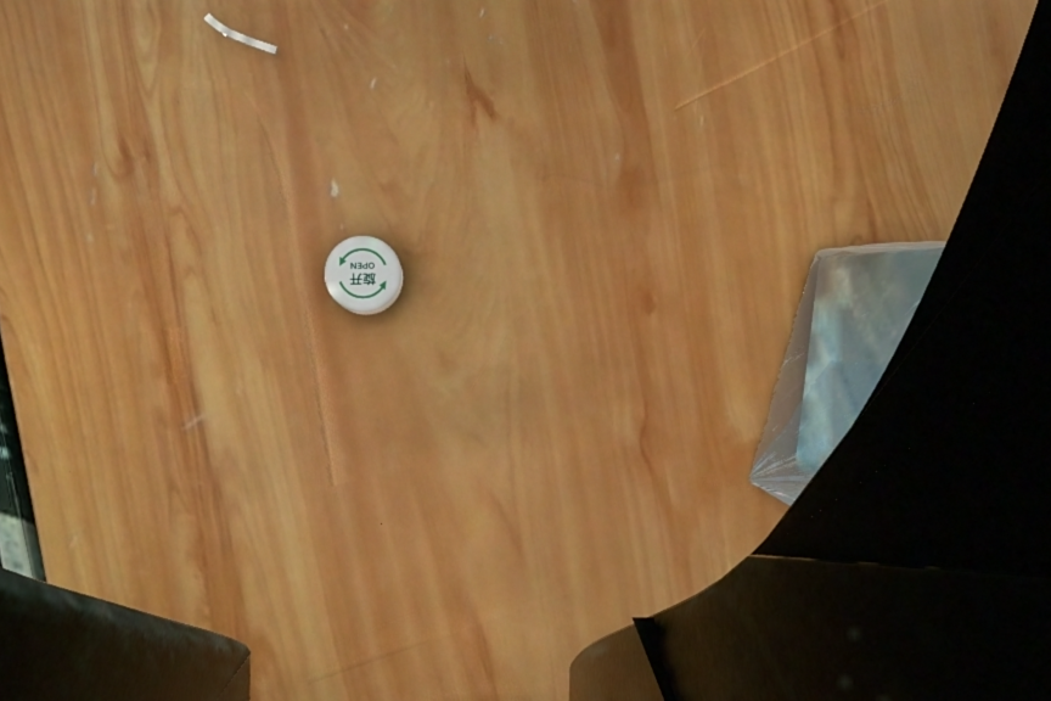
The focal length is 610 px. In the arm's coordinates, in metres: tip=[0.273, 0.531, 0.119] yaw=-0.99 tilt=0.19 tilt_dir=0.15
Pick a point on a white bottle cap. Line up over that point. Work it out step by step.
White bottle cap: pixel (358, 270)
Spot straight below the gripper: (412, 461)
Error right in the picture ≈ -0.021 m
Error up in the picture ≈ 0.077 m
Picture right, in the arm's axes = (cos(yaw), sin(yaw)) = (cos(-0.99), sin(-0.99)) = (0.549, -0.836)
Picture up, in the arm's axes = (-sin(yaw), cos(yaw)) = (0.836, 0.549)
Move = error right * picture right + error up * picture up = -0.021 * (0.549, -0.836) + 0.077 * (0.836, 0.549) = (0.053, 0.060) m
New position = tip + move = (0.273, 0.531) + (0.053, 0.060) = (0.326, 0.591) m
Length of the move = sqrt(0.053^2 + 0.060^2) = 0.080 m
Already lined up (within 0.02 m)? 0.080 >= 0.02, so no
